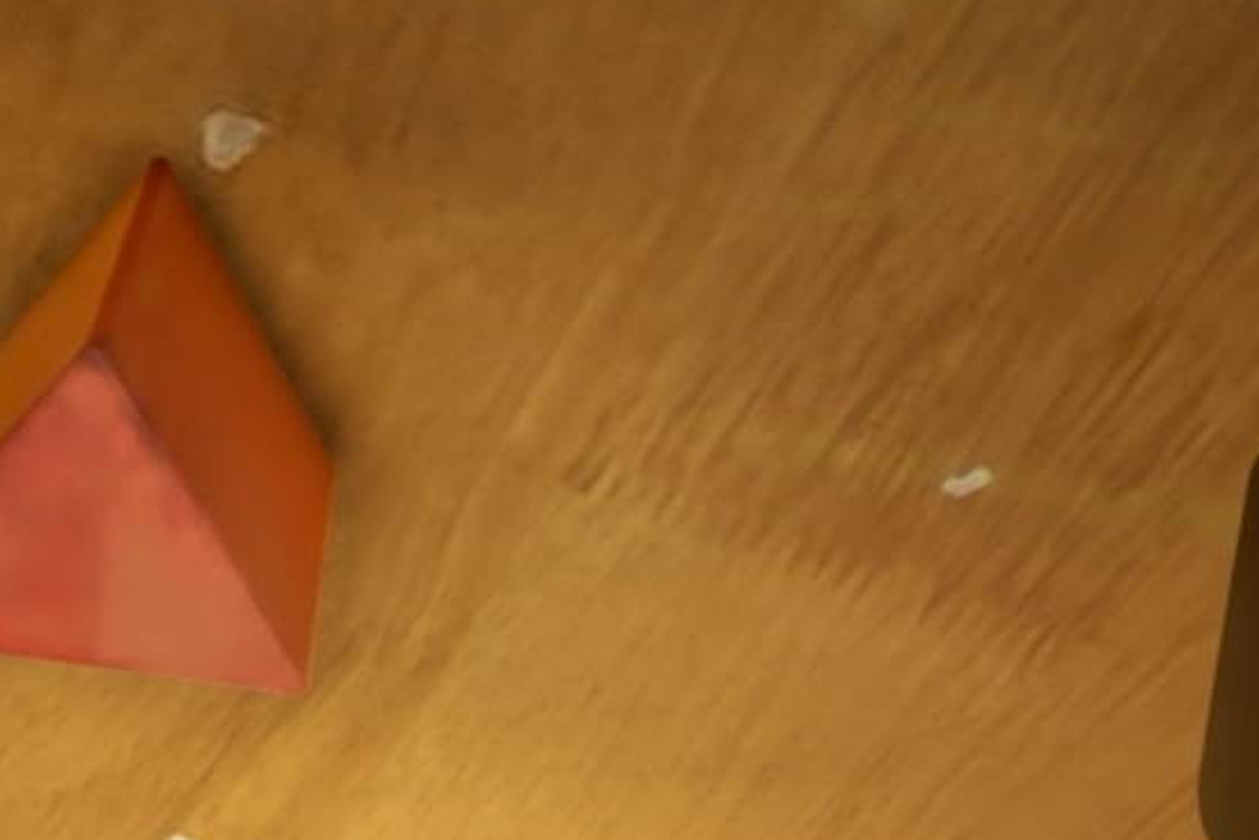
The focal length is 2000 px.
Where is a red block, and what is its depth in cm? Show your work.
Pixel: (168, 436)
Edges: (73, 663), (141, 171)
Apparent size = √((141 − 73)² + (663 − 171)²) = 497 px
Physical size ≈ 5.2 cm
Depth = focal length × physical size / apparent size = 2000 × 5.2 / 497 = 20.9 cm
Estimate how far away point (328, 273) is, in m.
0.228
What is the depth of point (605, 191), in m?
0.223
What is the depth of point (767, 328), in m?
0.233
